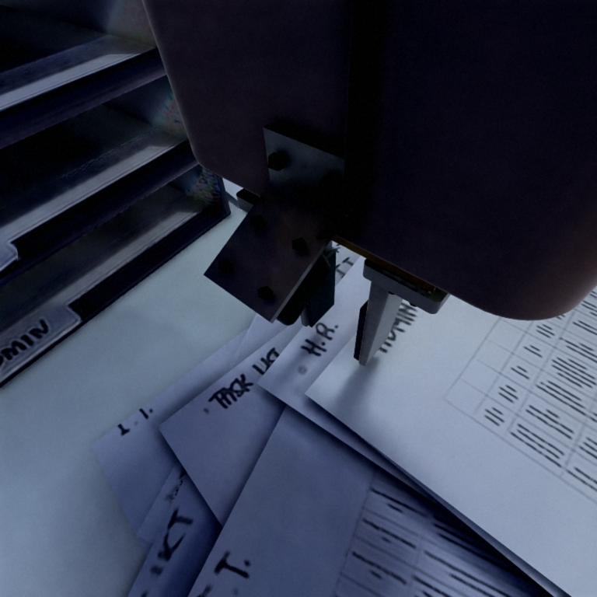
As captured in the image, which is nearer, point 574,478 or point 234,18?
point 234,18

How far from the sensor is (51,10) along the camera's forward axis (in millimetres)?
295

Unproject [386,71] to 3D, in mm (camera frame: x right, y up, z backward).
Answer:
(17, 43, -68)

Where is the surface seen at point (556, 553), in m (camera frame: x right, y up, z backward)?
(0.100, -0.099, -0.141)

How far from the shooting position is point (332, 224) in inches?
3.71

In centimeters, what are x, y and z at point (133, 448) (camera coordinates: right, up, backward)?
(-9.5, -8.7, -20.9)

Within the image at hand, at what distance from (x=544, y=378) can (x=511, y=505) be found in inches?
2.66

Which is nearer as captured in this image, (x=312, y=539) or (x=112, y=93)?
(x=312, y=539)

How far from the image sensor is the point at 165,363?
24.4cm

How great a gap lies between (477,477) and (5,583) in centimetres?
22.7

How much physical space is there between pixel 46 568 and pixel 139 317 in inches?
5.90

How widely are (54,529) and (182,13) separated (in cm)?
23.5

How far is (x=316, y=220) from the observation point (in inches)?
3.93

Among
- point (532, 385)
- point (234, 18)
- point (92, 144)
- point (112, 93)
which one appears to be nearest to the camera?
point (234, 18)

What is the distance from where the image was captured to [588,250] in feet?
0.225

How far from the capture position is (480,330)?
205 mm

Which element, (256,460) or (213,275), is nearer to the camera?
(213,275)

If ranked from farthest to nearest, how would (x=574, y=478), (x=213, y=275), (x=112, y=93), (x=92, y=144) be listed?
(x=92, y=144), (x=112, y=93), (x=574, y=478), (x=213, y=275)

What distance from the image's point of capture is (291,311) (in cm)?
10.5

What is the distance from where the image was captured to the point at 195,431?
7.89 inches

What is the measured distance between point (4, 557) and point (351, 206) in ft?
0.783

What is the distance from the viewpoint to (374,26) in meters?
0.064

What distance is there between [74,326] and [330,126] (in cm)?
25.5
